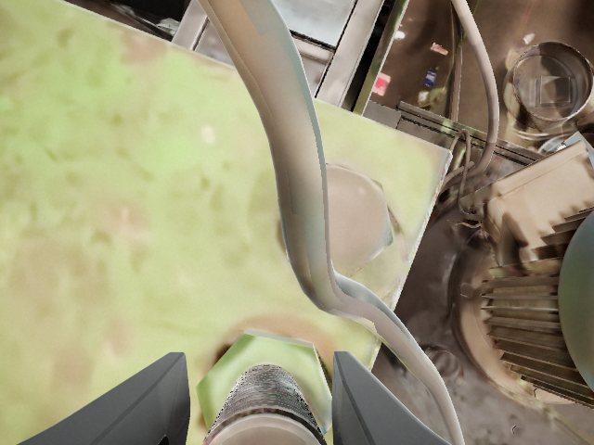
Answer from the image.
Question: Tell me if the point at <41, 270> is farther away than the point at <484, 35>.
Answer: no

Question: So how far away from us is the point at <159, 381> in this picture, in cm? No need to be exact. Spell it out.
Answer: seven centimetres

Question: Which is closest to the camera between the point at <425, 166> and the point at <508, 170>?
Answer: the point at <425, 166>

Question: The point at <76, 352> and the point at <551, 324>: which is further from the camera?
Answer: the point at <551, 324>

Question: How far would I have to move to get from the point at <425, 166> to the point at <41, 270> in a straight line, in cm? No need to be exact. Spell it out.
Answer: fourteen centimetres

